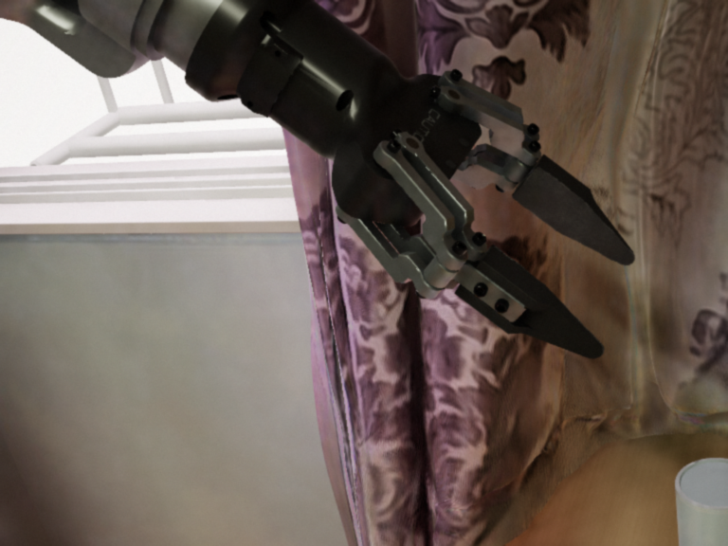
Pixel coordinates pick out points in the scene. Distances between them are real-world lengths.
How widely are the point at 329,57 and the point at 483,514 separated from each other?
0.444 metres

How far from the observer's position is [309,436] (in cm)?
103.9

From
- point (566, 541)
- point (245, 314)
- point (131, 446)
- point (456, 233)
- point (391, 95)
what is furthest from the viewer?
point (131, 446)

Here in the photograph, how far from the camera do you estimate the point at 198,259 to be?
0.979 m

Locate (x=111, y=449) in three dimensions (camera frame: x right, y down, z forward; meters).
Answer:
(-0.291, 0.204, 1.179)

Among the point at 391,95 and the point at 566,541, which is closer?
the point at 391,95

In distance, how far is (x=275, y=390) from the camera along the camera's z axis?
1025 mm

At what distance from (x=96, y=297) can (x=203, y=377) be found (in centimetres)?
13.9

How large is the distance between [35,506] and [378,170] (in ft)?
3.491

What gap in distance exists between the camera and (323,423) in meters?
0.841

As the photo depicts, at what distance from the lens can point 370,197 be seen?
1.274 feet

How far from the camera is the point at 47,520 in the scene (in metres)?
1.305

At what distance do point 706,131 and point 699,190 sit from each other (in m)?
0.041

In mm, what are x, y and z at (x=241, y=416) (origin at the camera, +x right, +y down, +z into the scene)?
(-128, 149, 1064)

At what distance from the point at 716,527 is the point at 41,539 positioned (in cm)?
103.8

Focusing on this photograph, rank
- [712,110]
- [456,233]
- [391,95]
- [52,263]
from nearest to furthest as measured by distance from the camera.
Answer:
[456,233] < [391,95] < [712,110] < [52,263]

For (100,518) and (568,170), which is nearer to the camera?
(568,170)

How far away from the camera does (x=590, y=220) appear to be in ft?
1.477

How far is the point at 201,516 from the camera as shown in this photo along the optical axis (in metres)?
1.174

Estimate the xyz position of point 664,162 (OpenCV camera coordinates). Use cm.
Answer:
(21.0, -7.7, 71.7)

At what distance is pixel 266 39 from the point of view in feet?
1.302

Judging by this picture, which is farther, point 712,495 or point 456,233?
point 712,495

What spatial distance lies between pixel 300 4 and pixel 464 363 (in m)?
0.324
